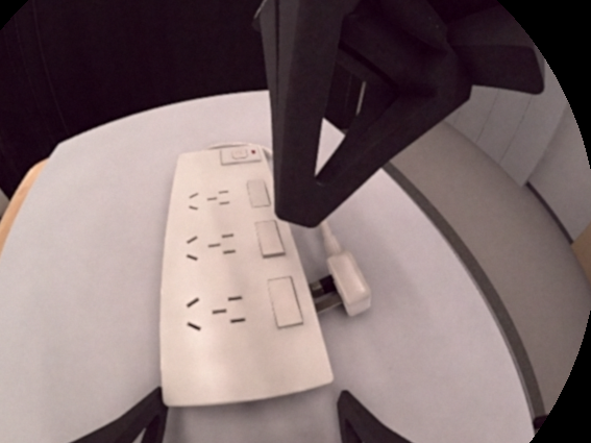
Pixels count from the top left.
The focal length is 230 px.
How much more must the gripper move forward for its fingers to be level with the white power strip at (222, 201)?
103 mm.
Does the robot need to move its hand up or down, as its camera sees things, to point at the white power cord at (347, 274)?
Up.
gripper pushed 82 mm where it points... still short of the white power cord at (347, 274)? Answer yes or no.
No.
How far do I shift left or right to line up with the white power cord at (347, 274)?
Right: 53 mm.
how do i move the hand so it points straight at the spot at pixel (257, 343), left/right and up/down
Right: 3 mm, up: 24 mm.
Which way should the end effector shift to line up with the white power strip at (222, 201), left or right?
Left.
What tool-frame translation puts the tip on the spot at pixel (387, 334)?
Right: 90 mm, up: 6 mm, forward: 39 mm.
What's the vertical misalignment between the gripper heading and the white power strip at (222, 201), seen in the wrist cam?
Up: 82 mm.
